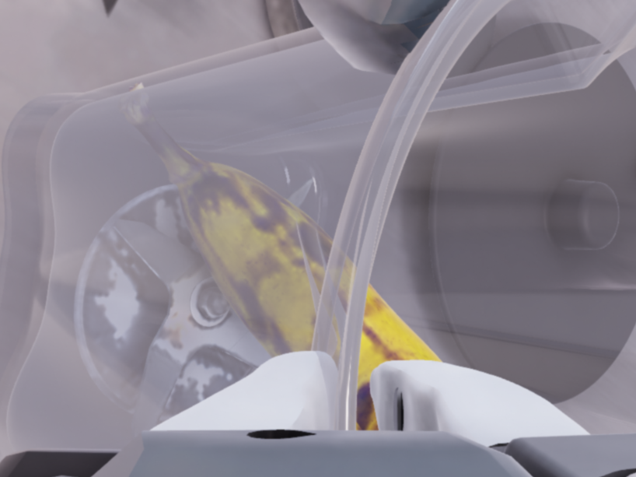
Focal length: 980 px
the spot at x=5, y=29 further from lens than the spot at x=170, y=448 Yes.
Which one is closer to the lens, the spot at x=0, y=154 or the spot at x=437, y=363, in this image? The spot at x=437, y=363.
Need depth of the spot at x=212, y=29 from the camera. 0.343 metres.
